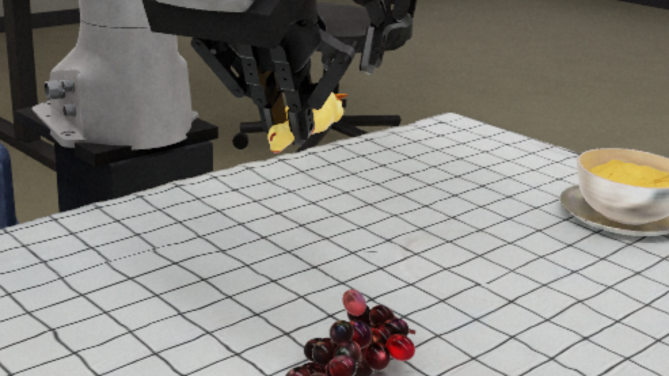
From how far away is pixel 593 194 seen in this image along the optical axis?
927 millimetres

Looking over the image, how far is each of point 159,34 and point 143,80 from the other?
5.6 centimetres

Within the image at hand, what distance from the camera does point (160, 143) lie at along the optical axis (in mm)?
1080

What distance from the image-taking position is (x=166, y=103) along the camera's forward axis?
1.08m

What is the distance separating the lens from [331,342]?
635 mm

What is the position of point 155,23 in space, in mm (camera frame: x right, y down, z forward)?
(-117, -107, 597)

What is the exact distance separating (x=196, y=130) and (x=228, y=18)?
56.6 cm

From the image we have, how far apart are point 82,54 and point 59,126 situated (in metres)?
0.10

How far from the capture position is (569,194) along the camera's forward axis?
1.00 metres

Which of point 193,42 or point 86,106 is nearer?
point 193,42

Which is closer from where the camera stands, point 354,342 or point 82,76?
point 354,342

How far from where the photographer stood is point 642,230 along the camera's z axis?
3.061 feet

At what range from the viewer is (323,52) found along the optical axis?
66.1 cm

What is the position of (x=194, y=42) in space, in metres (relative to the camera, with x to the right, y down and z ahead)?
(-0.105, -0.110, 0.691)

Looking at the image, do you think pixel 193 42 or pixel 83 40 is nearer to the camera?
pixel 193 42

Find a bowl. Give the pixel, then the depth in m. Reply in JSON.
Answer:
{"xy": [630, 200], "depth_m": 0.902}

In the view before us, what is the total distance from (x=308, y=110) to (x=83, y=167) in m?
0.47

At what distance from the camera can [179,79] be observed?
110.7cm
